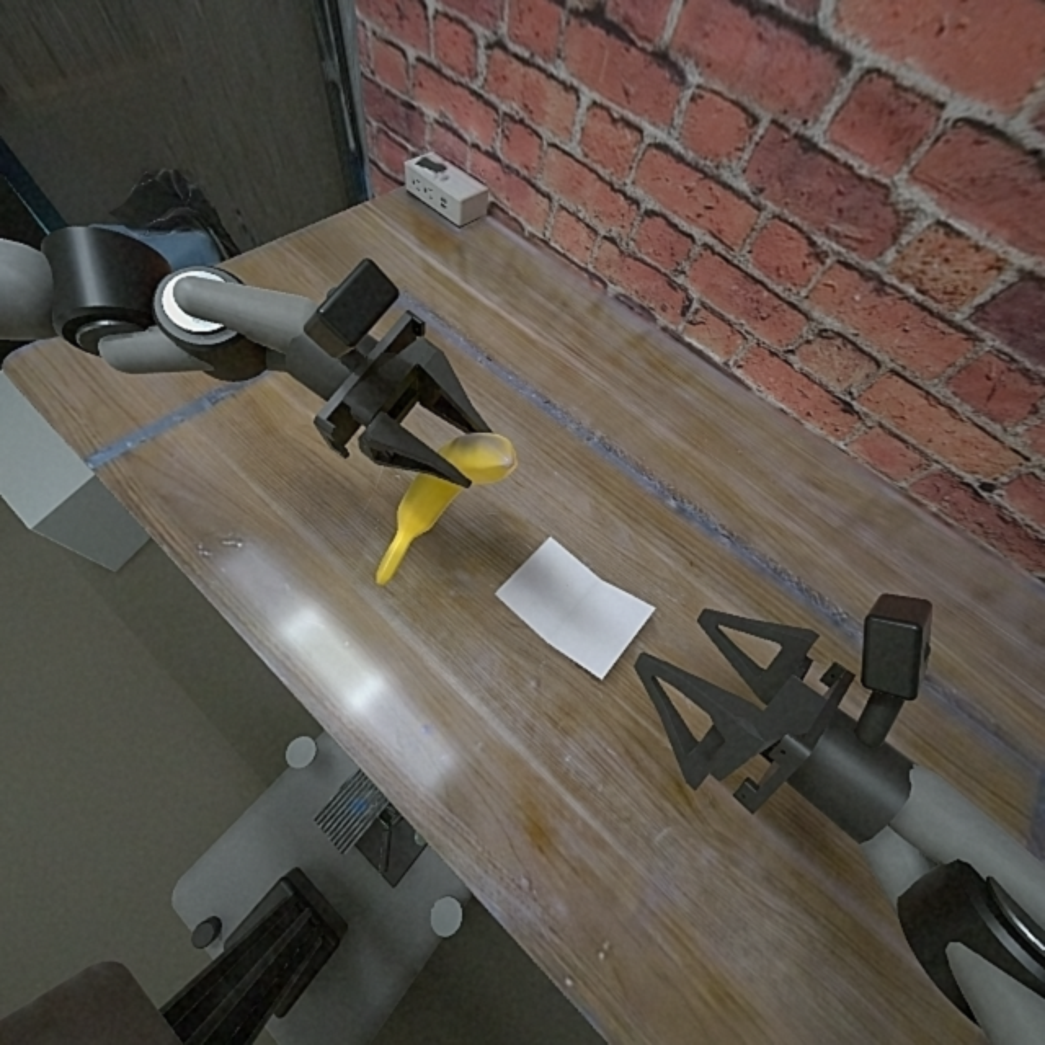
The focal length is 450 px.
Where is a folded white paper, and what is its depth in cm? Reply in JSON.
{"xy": [583, 598], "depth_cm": 52.1}
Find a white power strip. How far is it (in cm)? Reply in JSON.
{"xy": [467, 193], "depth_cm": 76.8}
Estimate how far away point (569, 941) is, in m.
0.386
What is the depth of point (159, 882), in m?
1.012
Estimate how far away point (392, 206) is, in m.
0.801
